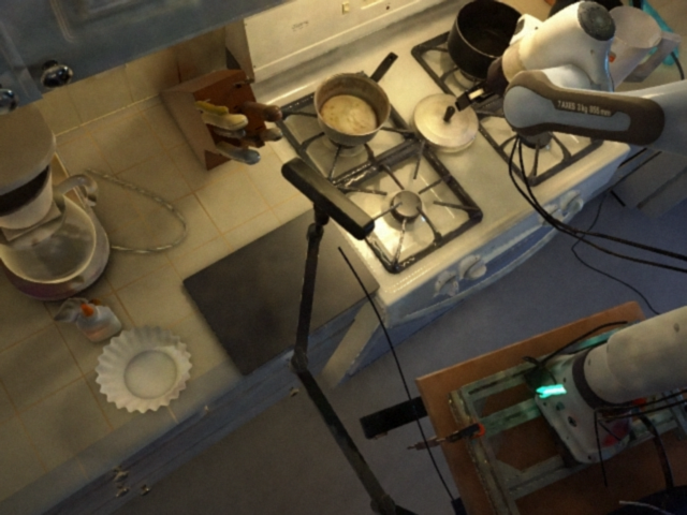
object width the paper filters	0.15m
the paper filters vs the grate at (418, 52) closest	the paper filters
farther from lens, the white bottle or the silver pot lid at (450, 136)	the silver pot lid
